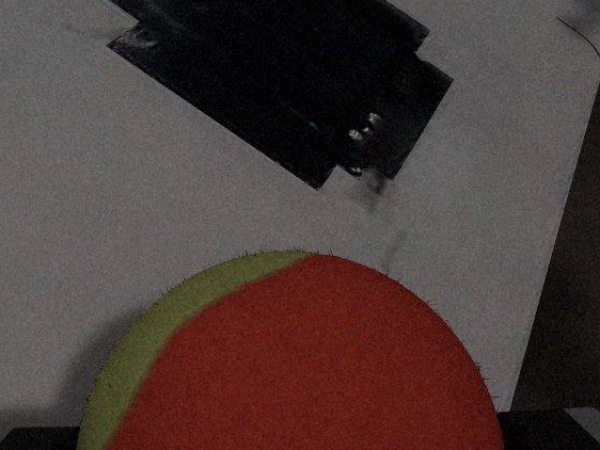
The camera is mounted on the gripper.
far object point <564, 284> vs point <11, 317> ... point <564, 284>
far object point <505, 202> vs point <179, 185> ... point <505, 202>
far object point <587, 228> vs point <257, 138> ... point <587, 228>
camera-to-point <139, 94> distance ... 20.4 centimetres
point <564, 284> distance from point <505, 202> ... 126.3 centimetres
